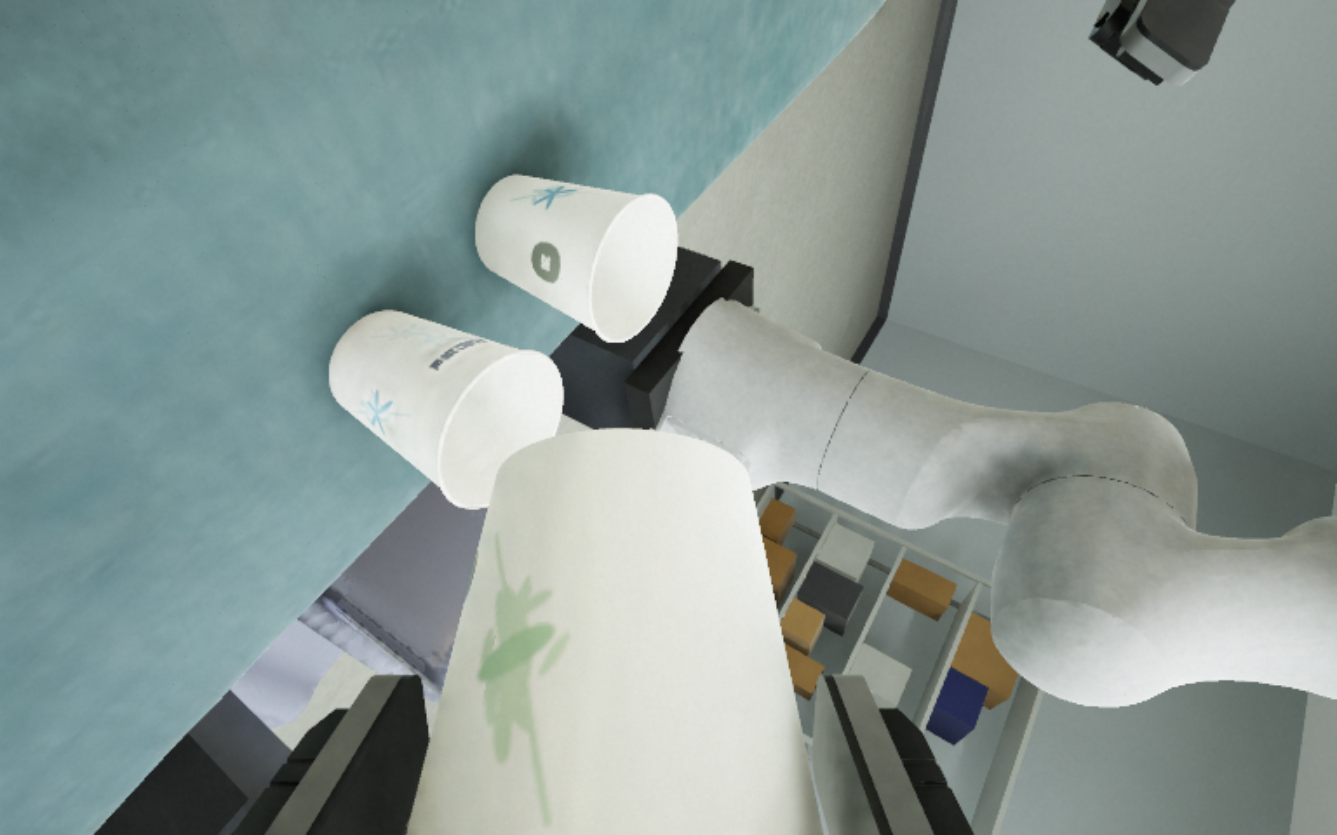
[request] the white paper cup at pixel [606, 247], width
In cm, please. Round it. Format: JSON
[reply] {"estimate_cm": 6}
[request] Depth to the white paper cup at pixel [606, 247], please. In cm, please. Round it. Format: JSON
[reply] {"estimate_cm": 35}
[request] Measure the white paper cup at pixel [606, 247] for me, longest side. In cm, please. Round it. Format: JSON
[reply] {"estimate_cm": 10}
